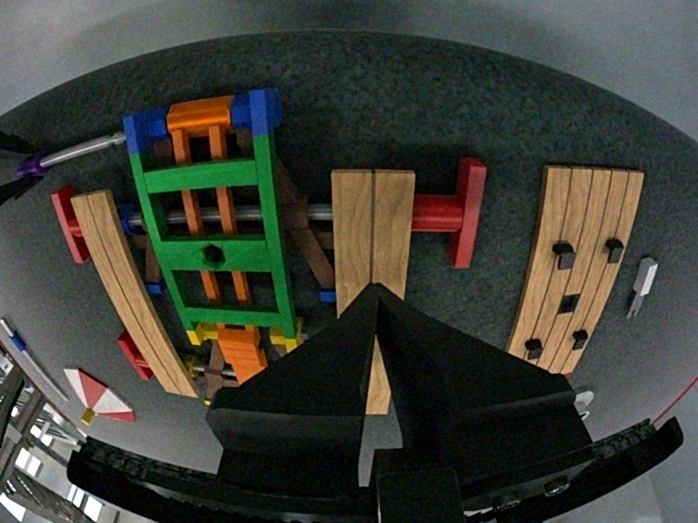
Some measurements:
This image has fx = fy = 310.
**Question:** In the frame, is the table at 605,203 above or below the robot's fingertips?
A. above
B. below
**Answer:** A. above

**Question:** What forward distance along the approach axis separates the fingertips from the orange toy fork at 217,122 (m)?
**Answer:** 0.017 meters

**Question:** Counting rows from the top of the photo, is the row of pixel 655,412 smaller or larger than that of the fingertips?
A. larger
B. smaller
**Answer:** A. larger

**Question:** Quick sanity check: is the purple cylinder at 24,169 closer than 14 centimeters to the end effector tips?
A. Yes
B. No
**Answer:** B. No

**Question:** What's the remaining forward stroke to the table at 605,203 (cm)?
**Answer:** 2.2 centimeters

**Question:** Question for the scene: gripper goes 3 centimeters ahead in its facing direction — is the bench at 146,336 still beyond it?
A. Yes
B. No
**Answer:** B. No

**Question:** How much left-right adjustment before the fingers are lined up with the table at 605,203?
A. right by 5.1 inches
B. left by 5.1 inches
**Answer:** A. right by 5.1 inches

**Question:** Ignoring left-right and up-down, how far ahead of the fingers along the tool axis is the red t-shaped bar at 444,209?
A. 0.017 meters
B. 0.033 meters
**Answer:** A. 0.017 meters

